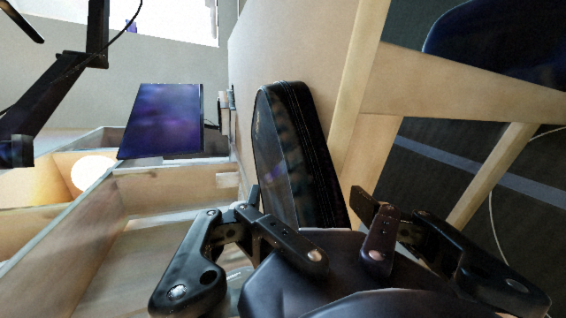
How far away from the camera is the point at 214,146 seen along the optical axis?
130.3cm

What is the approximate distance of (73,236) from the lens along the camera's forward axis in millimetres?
444

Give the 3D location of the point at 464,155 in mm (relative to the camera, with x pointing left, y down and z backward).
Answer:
(-693, -12, -640)

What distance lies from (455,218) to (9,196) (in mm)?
1363

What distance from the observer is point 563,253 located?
1.524 ft

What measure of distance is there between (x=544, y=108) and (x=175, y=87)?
4.407ft

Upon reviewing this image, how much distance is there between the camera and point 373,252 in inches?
2.76

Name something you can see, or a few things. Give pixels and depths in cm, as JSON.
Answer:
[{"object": "computer monitor", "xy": [167, 120], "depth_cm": 82.3}]

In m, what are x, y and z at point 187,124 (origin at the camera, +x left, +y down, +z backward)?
(0.470, -0.168, -0.830)

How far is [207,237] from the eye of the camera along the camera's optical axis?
83mm

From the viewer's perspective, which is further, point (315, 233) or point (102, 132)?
point (102, 132)

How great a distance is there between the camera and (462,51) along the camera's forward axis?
44.7 centimetres

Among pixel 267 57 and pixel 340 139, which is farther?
pixel 267 57

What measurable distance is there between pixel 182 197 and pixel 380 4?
2.868ft

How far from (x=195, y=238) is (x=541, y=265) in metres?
0.952

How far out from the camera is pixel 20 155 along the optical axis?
195 millimetres

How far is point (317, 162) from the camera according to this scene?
153 mm

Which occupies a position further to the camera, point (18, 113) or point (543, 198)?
point (543, 198)
